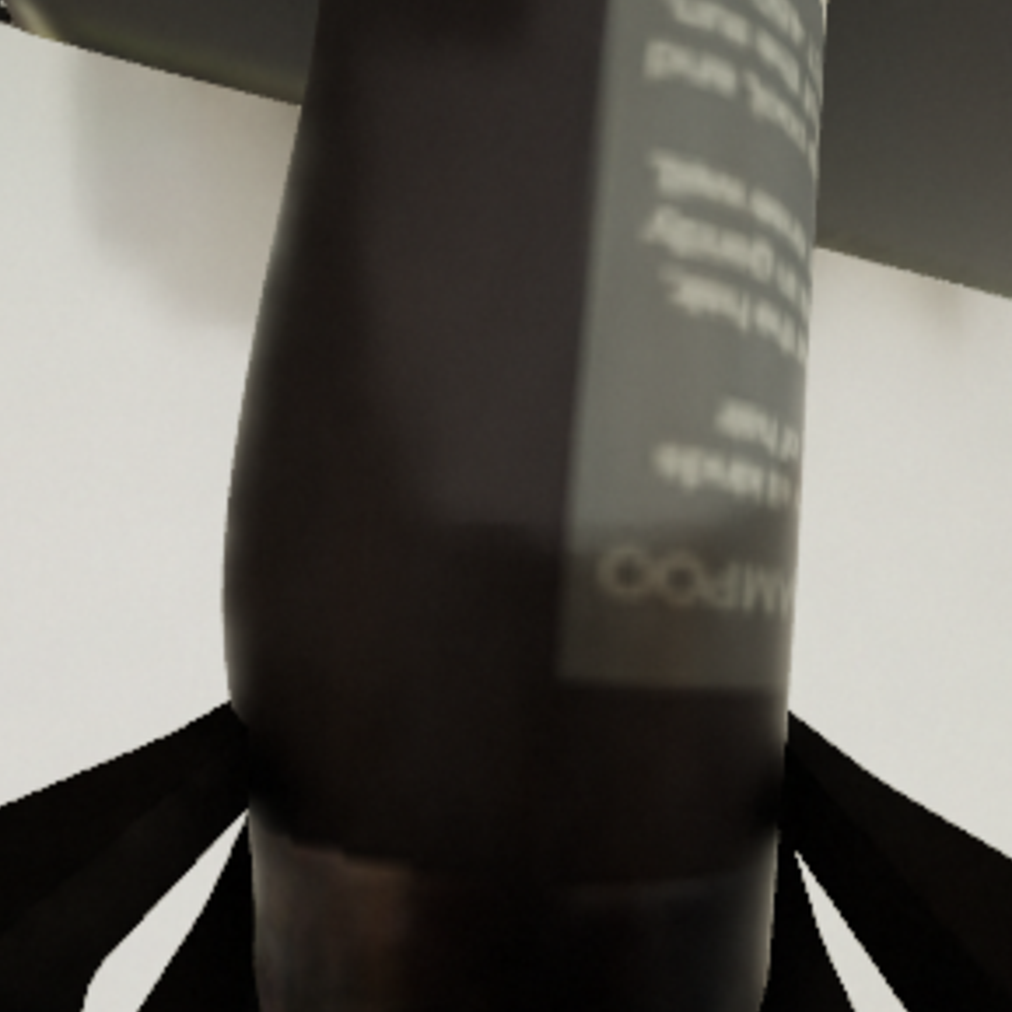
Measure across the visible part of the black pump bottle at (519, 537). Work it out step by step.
Physical span ≈ 6.2 cm
Endpoints: (224, 522), (798, 552)
Span in pixels = √((798 - 224)² + (552 - 522)²) = 575 px
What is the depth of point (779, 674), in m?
0.083
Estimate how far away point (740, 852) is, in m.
0.078
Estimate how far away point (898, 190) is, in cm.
19.6
